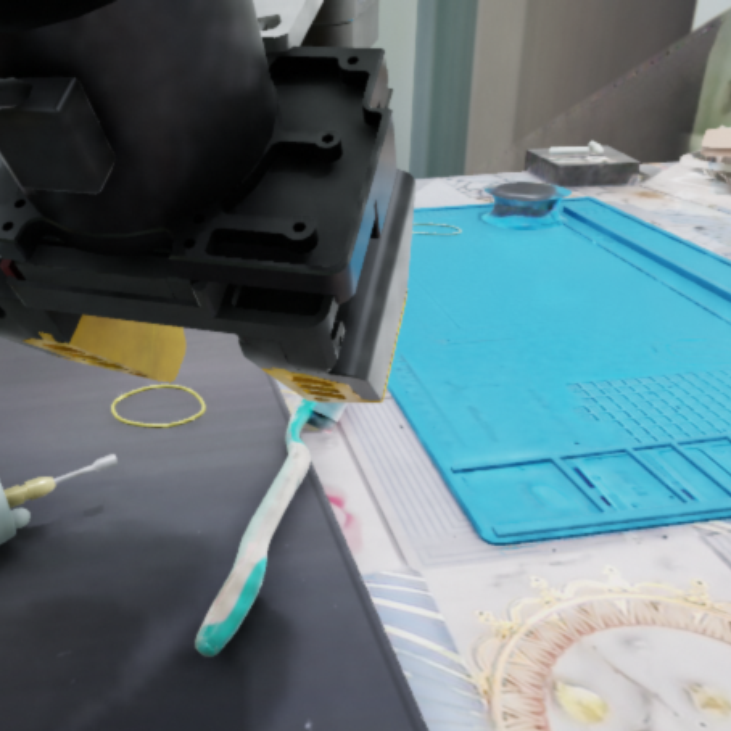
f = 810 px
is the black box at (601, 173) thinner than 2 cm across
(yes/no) no
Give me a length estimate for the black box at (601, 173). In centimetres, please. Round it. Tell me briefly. About 11 cm.
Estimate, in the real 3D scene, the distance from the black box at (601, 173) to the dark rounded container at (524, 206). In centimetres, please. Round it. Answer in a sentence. I get 19 cm.
